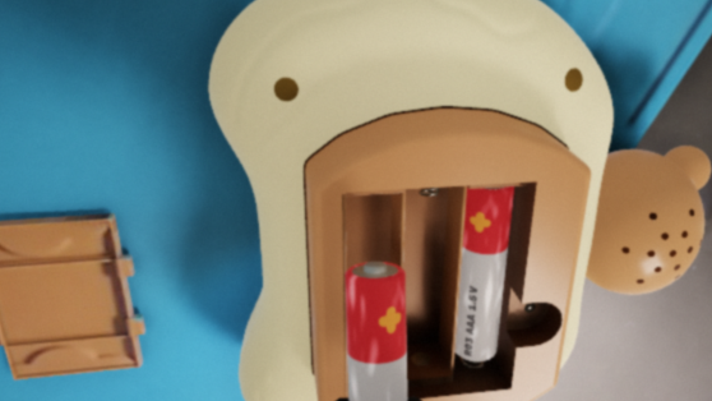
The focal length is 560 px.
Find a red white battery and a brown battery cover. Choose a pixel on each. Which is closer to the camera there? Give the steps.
Red white battery: pixel (383, 327), depth ≈ 9.3 cm
Brown battery cover: pixel (40, 286), depth ≈ 15.2 cm
Compare the depths: 9.3 < 15.2
Closer: red white battery
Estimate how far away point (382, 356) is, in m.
0.094
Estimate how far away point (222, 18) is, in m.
0.135
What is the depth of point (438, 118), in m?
0.107
